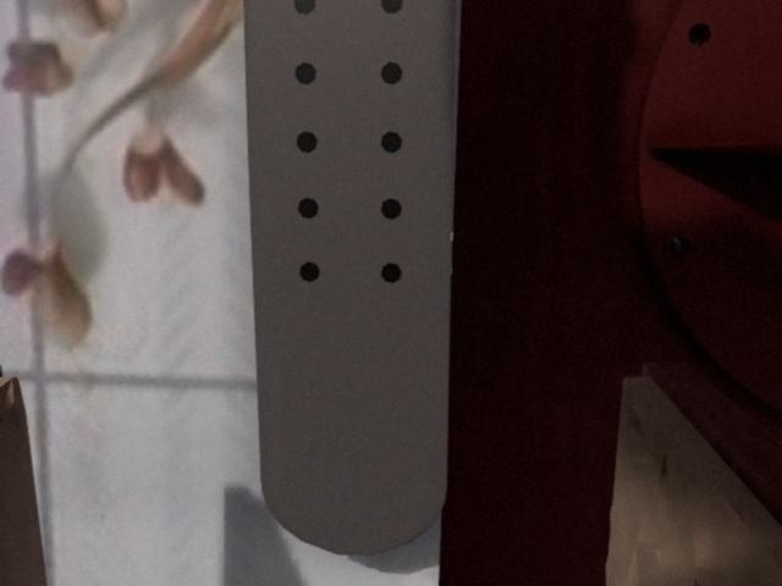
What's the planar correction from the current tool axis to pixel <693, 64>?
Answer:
It's 13 cm right and 4 cm up.
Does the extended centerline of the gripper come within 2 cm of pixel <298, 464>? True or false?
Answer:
True
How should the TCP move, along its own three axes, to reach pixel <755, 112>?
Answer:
The gripper should go 16 cm right, 2 cm up and 26 cm forward.
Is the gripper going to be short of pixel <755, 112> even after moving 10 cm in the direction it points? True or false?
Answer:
True
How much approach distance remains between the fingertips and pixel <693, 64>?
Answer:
27 cm ahead.
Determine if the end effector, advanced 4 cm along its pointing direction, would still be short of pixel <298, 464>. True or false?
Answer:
False
